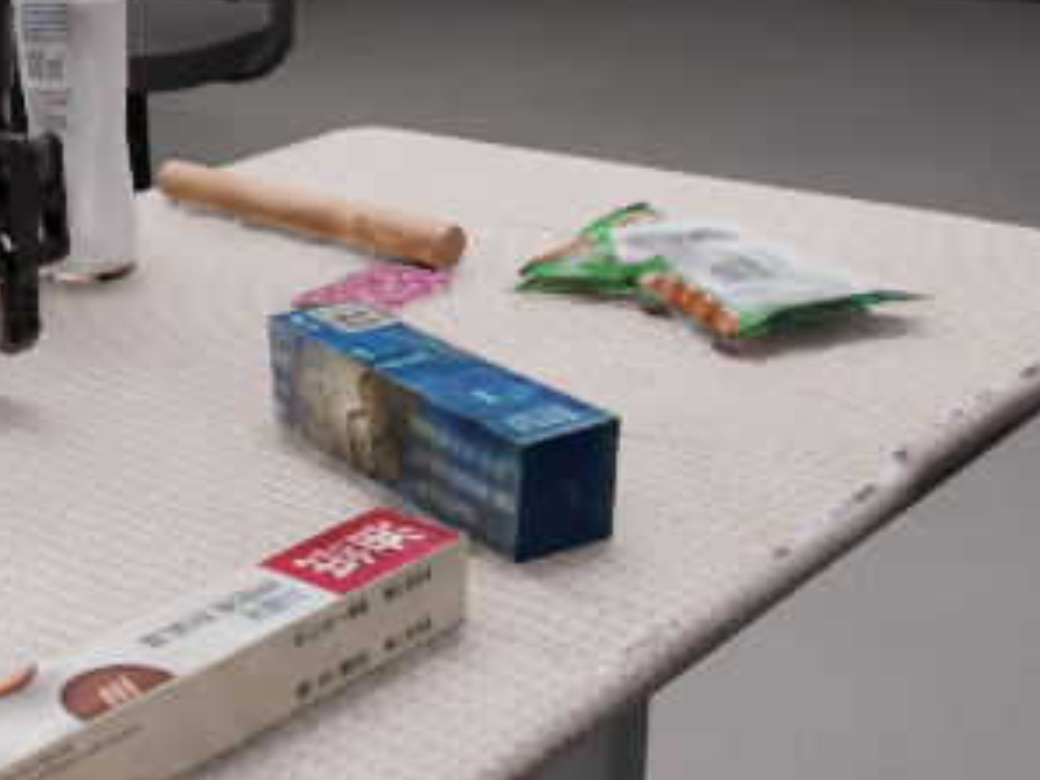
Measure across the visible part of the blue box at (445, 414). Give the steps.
Physical span: about 7.1 cm
Edge pixels: (406, 503), (472, 353)
Apparent span = sqrt((472 - 406)^2 + (503 - 353)^2) = 164 px
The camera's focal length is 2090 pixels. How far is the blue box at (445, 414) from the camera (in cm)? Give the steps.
Depth = focal length * physical span / apparent span = 2090 * 7.1 / 164 = 90.5 cm
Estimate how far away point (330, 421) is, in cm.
91.7
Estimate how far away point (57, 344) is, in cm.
108.7
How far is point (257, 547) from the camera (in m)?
0.84
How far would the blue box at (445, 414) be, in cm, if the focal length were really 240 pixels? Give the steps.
Depth = focal length * physical span / apparent span = 240 * 7.1 / 164 = 10.4 cm
